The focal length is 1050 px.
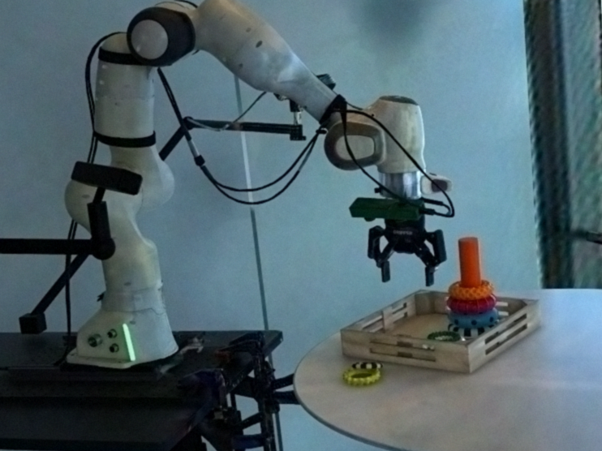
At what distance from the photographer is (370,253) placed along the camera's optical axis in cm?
197.2

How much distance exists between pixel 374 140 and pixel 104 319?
0.652 metres

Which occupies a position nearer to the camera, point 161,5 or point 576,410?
point 576,410

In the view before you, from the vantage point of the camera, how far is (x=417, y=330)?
2.133m

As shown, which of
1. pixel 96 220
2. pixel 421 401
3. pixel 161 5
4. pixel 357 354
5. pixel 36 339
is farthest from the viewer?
pixel 36 339

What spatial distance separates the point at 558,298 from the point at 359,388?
63.2cm

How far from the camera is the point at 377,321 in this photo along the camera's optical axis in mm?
2121

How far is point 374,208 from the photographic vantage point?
6.048 ft

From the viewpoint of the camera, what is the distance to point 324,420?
172.2 centimetres

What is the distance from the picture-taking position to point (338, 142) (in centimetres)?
187.1

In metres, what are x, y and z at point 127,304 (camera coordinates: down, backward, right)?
(0.154, -2.039, -0.337)

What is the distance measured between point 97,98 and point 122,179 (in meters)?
0.579

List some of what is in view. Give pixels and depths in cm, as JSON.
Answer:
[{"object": "blue ring", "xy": [453, 317], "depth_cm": 204.8}, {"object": "magenta ring", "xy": [488, 301], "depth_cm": 202.7}, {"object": "wooden tray", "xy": [423, 316], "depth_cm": 222.3}, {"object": "ring holder", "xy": [468, 262], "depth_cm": 202.9}]

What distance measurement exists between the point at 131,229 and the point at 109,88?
0.268m

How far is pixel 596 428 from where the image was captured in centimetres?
157.7

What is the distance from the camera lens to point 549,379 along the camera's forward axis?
180.1cm

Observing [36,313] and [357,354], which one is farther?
[36,313]

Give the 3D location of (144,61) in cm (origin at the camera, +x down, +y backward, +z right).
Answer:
(-29.0, -186.4, -27.7)
